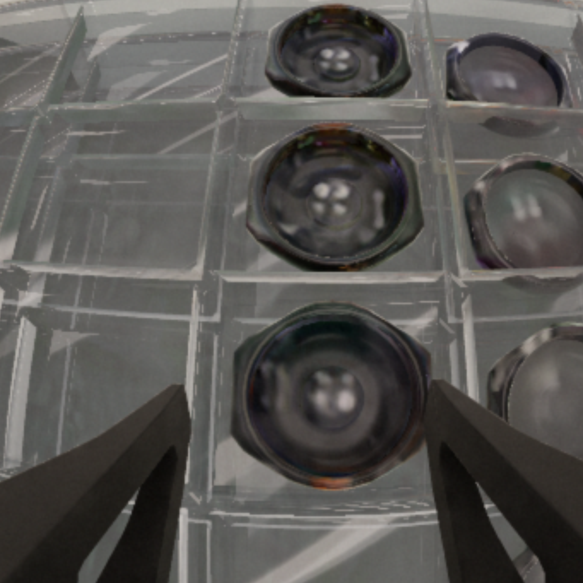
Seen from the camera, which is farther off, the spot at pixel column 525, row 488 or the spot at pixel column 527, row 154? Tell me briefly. The spot at pixel column 527, row 154, I'd say.
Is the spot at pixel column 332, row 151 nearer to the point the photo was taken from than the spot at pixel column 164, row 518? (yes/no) No
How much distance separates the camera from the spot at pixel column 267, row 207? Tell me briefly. Looks like 149 mm.
